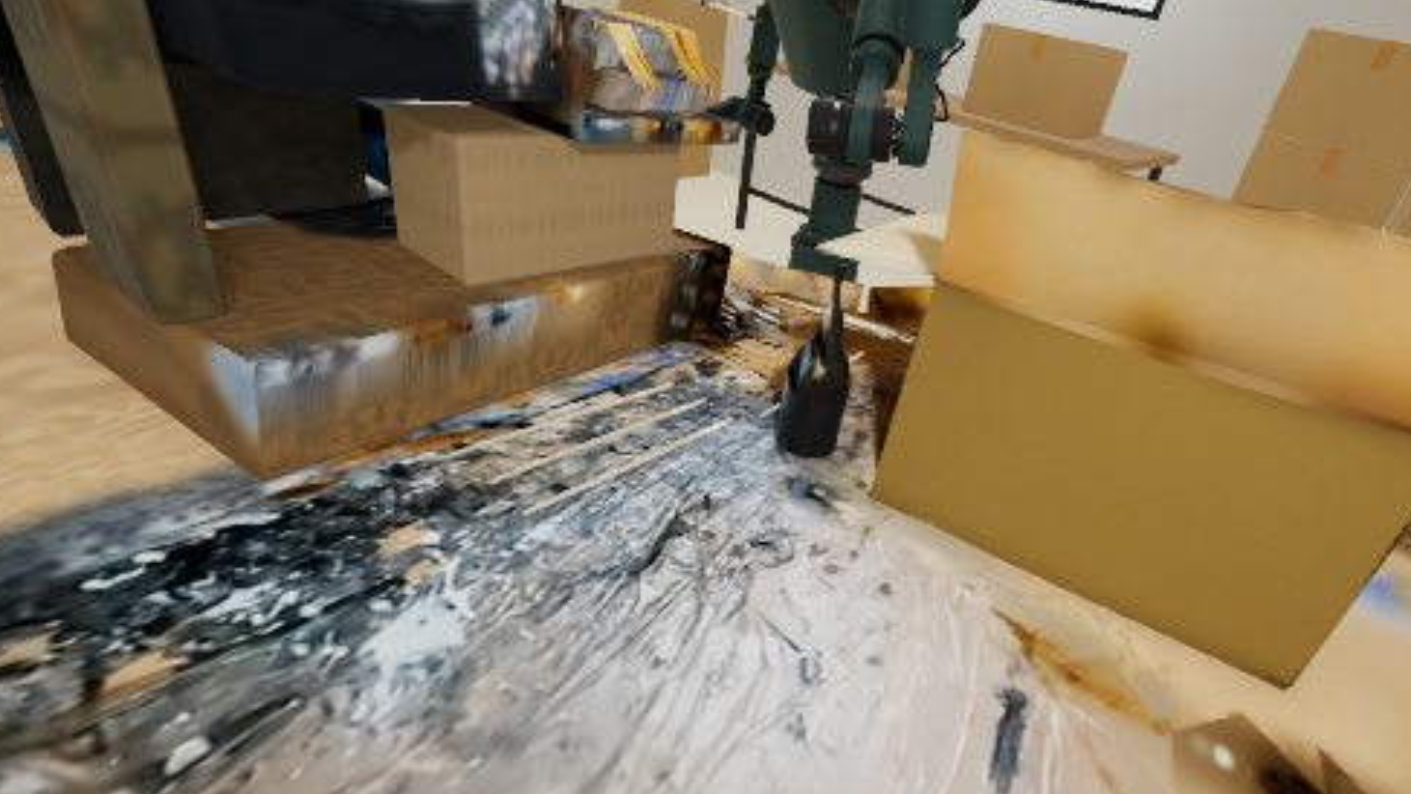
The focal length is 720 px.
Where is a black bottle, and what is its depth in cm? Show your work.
Position in the image: (806, 404)
Edges: (803, 457), (826, 336)
Span in pixels = √((826 − 803)² + (457 − 336)²) = 123 px
Physical span ≈ 9.6 cm
Depth = focal length × physical span / span in pixels = 720 × 9.6 / 123 = 56.2 cm
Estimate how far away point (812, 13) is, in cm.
119.7
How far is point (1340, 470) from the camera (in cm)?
38.8
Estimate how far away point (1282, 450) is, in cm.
39.5
